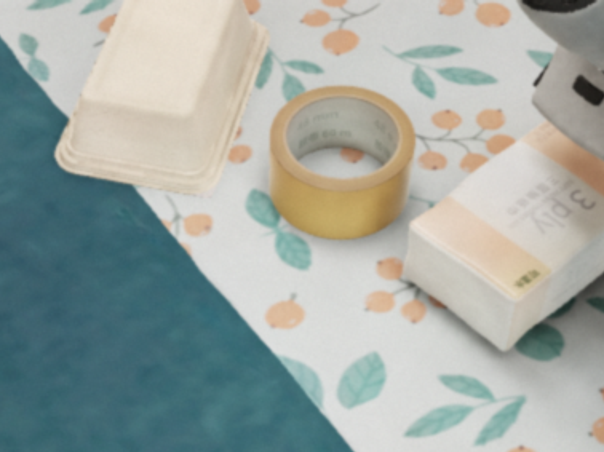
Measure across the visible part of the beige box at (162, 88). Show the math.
Actual span: about 11.6 cm
Opposite edges: (94, 64), (242, 117)
Span in the image = sqrt((242 - 94)^2 + (117 - 64)^2) = 157 px
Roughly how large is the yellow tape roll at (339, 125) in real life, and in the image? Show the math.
Actual span: about 10.9 cm
Opposite edges: (339, 239), (344, 86)
Span in the image = sqrt((344 - 339)^2 + (239 - 86)^2) = 153 px
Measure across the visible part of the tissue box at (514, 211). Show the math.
Actual span: about 10.4 cm
Opposite edges: (479, 167), (579, 292)
Span in the image = sqrt((579 - 479)^2 + (292 - 167)^2) = 160 px
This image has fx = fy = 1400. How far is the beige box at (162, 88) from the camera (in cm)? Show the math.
Depth = focal length * actual span / span in the image = 1400 * 11.6 / 157 = 103.4 cm
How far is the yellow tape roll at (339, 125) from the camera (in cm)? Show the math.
Depth = focal length * actual span / span in the image = 1400 * 10.9 / 153 = 99.7 cm
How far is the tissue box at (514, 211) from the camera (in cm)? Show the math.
Depth = focal length * actual span / span in the image = 1400 * 10.4 / 160 = 91.0 cm
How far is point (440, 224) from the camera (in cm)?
89.0
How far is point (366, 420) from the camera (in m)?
0.87
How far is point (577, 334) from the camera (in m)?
0.91
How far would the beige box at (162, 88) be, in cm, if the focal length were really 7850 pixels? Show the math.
Depth = focal length * actual span / span in the image = 7850 * 11.6 / 157 = 580.0 cm
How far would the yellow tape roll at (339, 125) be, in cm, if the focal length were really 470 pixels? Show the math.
Depth = focal length * actual span / span in the image = 470 * 10.9 / 153 = 33.5 cm
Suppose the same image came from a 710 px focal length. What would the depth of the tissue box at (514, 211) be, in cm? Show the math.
Depth = focal length * actual span / span in the image = 710 * 10.4 / 160 = 46.1 cm
